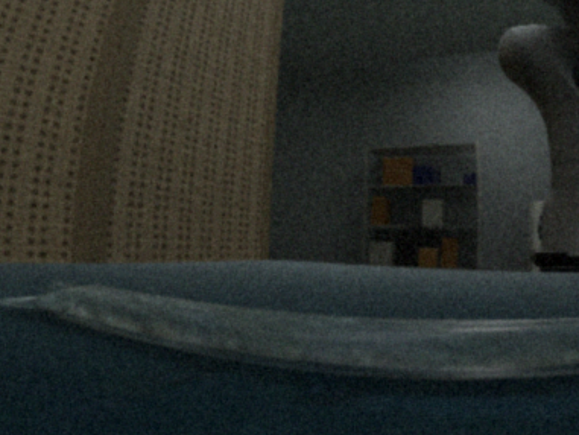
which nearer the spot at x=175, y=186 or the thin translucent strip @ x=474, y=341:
the thin translucent strip @ x=474, y=341
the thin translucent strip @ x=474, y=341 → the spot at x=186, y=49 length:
82.0 cm
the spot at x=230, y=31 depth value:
84.3 cm
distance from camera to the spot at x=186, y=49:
73.2 cm
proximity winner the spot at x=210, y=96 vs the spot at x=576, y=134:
the spot at x=576, y=134
